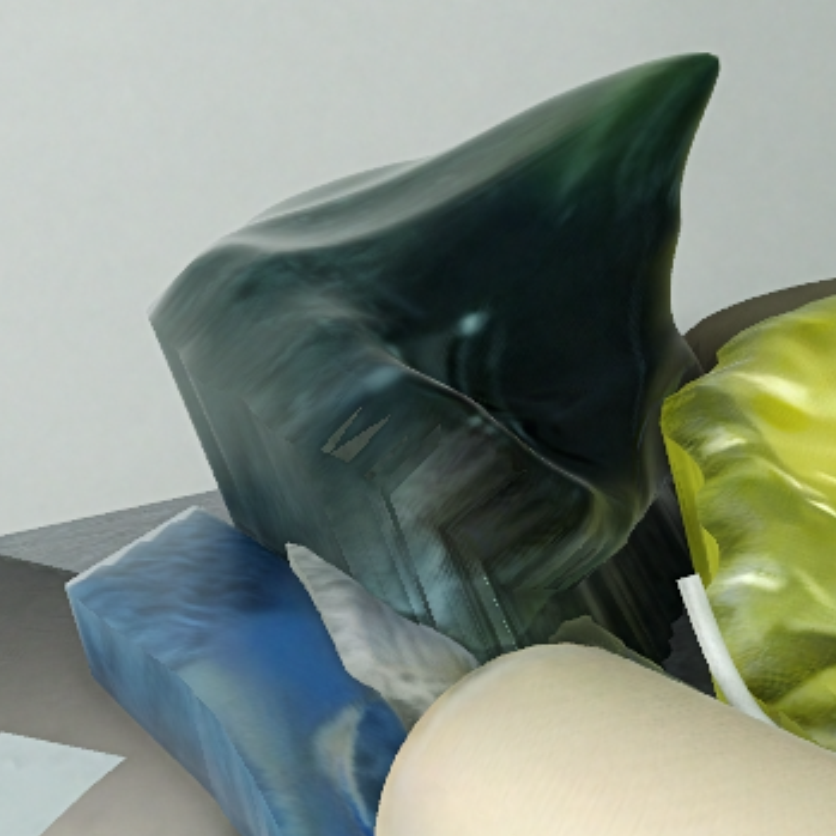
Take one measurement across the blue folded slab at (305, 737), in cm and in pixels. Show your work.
Actual span ~ 4.6 cm
Edge pixels: (220, 804), (370, 687)
Span in pixels = sqrt((370 - 220)**2 + (804 - 687)**2) = 190 px
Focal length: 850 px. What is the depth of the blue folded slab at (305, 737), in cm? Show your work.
Distance from the camera = focal length * actual span / span in pixels = 850 * 4.6 / 190 = 20.6 cm
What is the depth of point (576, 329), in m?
0.254
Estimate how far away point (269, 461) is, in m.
0.258
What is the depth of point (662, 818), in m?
0.118
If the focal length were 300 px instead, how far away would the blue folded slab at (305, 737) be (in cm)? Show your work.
Distance from the camera = focal length * actual span / span in pixels = 300 * 4.6 / 190 = 7.3 cm
